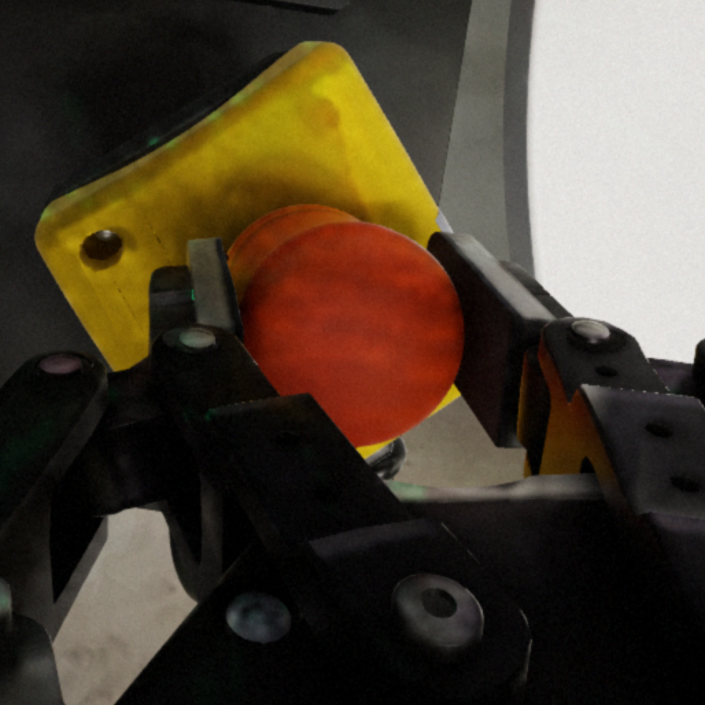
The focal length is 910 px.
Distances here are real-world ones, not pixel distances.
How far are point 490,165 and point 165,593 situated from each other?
0.635 meters

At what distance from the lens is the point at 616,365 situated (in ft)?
0.422

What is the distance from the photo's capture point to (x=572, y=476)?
0.109 meters

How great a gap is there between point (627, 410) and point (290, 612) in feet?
0.145

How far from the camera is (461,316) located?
154mm

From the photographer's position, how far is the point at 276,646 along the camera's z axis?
83 millimetres

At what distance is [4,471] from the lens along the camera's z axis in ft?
0.314

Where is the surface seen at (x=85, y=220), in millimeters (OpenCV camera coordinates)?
(-53, -26, 173)

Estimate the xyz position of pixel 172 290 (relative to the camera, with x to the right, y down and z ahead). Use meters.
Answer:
(-0.030, -0.010, 0.148)

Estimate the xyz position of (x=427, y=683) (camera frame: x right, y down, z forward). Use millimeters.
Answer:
(4, 22, 71)

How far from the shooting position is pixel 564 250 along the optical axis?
0.381m

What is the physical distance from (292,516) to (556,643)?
0.93 inches

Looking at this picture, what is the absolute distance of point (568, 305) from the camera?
38.7cm

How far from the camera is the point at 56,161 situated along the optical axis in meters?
0.257

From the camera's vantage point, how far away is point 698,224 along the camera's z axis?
0.390 metres
